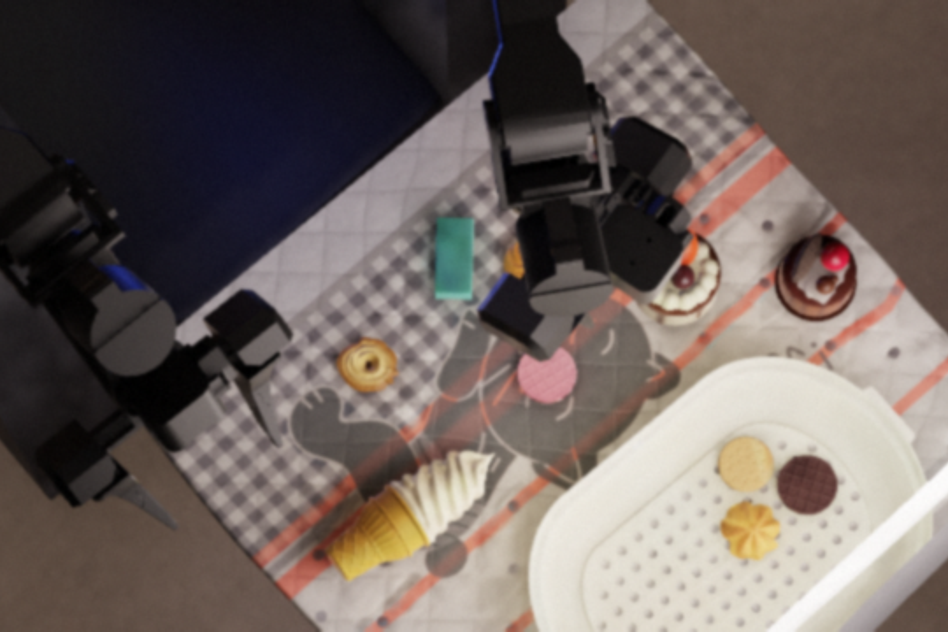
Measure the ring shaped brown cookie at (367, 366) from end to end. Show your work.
True size: about 4.3 cm
Edge pixels: (346, 381), (393, 349)
Size in pixels = sqrt((393 - 346)^2 + (381 - 349)^2) = 57 px
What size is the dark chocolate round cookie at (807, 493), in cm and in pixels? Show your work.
True size: about 4.6 cm
Edge pixels: (807, 455), (807, 515)
Size in pixels = 515 - 455 = 60 px
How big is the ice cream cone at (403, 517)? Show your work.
True size: about 14.2 cm
Edge pixels: (333, 564), (491, 459)
Size in pixels = sqrt((491 - 333)^2 + (564 - 459)^2) = 190 px
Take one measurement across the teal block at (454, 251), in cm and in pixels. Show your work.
True size: about 6.2 cm
Edge pixels: (454, 217), (454, 298)
Size in pixels = 298 - 217 = 81 px
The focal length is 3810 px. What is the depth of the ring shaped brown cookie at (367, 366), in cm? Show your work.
Depth = focal length * true size / size in pixels = 3810 * 4.3 / 57 = 287.4 cm
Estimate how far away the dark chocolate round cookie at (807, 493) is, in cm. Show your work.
Depth = focal length * true size / size in pixels = 3810 * 4.6 / 60 = 292.1 cm
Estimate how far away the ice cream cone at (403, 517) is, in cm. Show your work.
Depth = focal length * true size / size in pixels = 3810 * 14.2 / 190 = 284.7 cm
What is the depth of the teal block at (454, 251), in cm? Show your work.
Depth = focal length * true size / size in pixels = 3810 * 6.2 / 81 = 291.6 cm
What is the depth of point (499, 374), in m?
2.868
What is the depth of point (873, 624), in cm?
214.0
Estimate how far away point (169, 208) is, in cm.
344.5
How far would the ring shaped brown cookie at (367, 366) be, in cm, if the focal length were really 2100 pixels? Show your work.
Depth = focal length * true size / size in pixels = 2100 * 4.3 / 57 = 158.4 cm
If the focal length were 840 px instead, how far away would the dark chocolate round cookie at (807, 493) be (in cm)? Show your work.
Depth = focal length * true size / size in pixels = 840 * 4.6 / 60 = 64.4 cm
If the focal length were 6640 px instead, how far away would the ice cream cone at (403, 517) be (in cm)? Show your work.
Depth = focal length * true size / size in pixels = 6640 * 14.2 / 190 = 496.3 cm
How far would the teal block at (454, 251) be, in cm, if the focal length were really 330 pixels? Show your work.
Depth = focal length * true size / size in pixels = 330 * 6.2 / 81 = 25.3 cm
